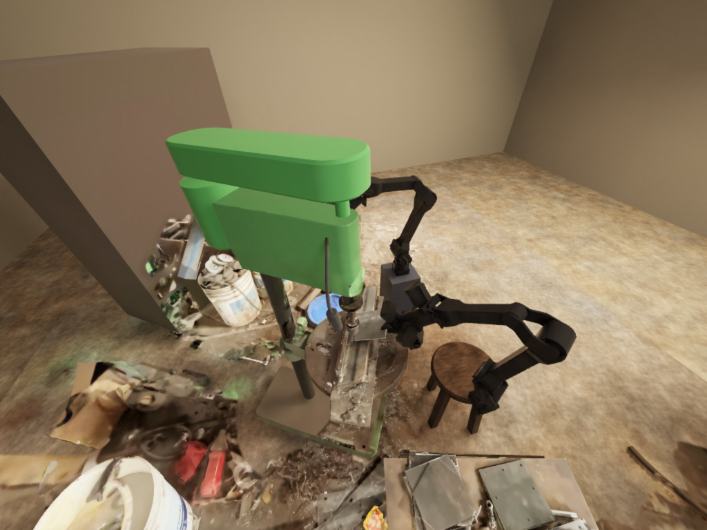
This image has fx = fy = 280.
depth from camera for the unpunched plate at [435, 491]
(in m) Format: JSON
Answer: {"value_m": 0.67}
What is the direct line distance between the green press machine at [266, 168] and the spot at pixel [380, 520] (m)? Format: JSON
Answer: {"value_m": 1.28}
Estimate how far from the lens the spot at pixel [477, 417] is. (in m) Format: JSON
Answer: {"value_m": 1.19}
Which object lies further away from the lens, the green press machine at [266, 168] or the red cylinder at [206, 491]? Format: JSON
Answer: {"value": "red cylinder"}
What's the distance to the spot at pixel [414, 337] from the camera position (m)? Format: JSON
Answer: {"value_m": 0.83}
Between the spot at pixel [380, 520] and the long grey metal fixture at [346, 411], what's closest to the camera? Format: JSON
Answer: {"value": "long grey metal fixture at [346, 411]"}
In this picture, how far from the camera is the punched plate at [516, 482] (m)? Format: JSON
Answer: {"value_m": 0.69}
